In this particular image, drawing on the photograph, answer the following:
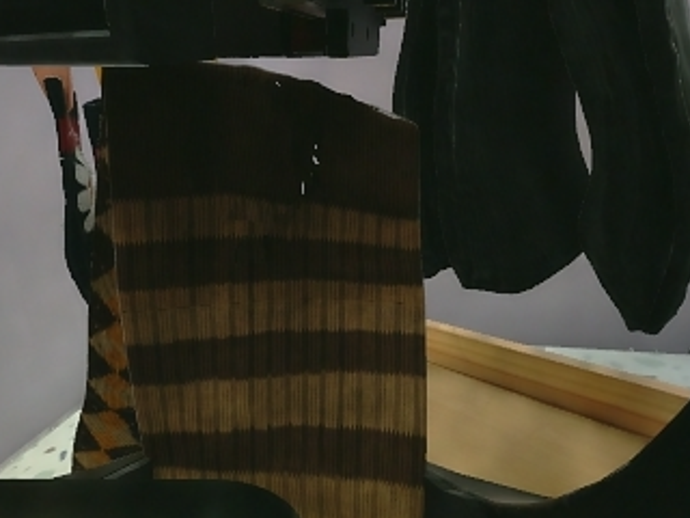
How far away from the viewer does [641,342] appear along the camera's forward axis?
635 millimetres

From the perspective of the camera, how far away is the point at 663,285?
23.4 centimetres

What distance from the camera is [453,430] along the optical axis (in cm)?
44.2

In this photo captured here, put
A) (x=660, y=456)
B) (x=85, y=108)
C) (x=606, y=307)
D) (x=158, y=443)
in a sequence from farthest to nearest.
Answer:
(x=606, y=307) → (x=85, y=108) → (x=158, y=443) → (x=660, y=456)

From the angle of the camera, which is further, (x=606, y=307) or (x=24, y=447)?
(x=606, y=307)

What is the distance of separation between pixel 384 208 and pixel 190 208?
0.129 ft

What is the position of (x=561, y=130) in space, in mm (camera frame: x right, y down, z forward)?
(160, -96, 371)

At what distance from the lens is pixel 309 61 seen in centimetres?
61.3

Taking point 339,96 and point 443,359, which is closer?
point 339,96

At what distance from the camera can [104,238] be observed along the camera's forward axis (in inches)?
7.41

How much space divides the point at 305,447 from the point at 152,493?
0.087m

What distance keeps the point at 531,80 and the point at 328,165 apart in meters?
0.282

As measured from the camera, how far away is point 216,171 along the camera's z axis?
92 mm

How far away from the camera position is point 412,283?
10.3 cm

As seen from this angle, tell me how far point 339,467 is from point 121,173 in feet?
0.253

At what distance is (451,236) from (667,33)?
121 millimetres

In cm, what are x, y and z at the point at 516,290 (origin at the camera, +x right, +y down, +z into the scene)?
(9.3, 1.7, 27.3)

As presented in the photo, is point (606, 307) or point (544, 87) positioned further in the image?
point (606, 307)

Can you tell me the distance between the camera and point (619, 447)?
417 millimetres

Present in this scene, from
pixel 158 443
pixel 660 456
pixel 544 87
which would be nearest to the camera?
pixel 660 456

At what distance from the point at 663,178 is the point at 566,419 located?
0.282 m

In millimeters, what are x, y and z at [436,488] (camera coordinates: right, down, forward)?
(17, 45, 94)

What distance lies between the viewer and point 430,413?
0.468 metres
